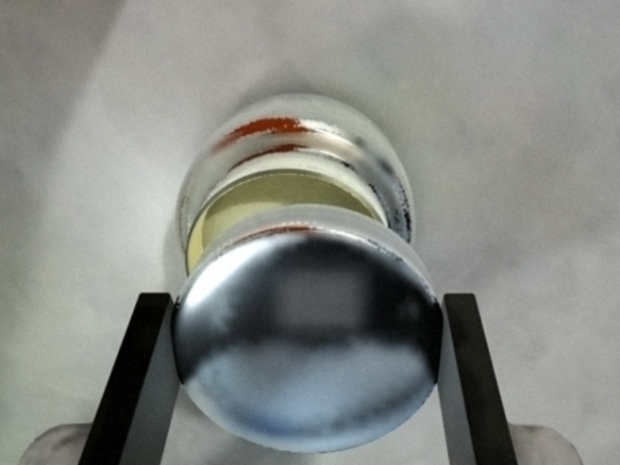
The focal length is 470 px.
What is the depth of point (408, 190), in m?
0.148
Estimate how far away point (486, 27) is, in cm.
16.6
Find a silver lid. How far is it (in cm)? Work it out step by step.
Location: (279, 315)
Endpoints: (170, 328), (443, 328)
Span in pixels = 443 - 170 = 273 px
Actual span ≈ 6.0 cm
Distance from the camera = focal length × actual span / span in pixels = 470 × 6.0 / 273 = 10.3 cm
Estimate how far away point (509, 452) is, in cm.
8.0
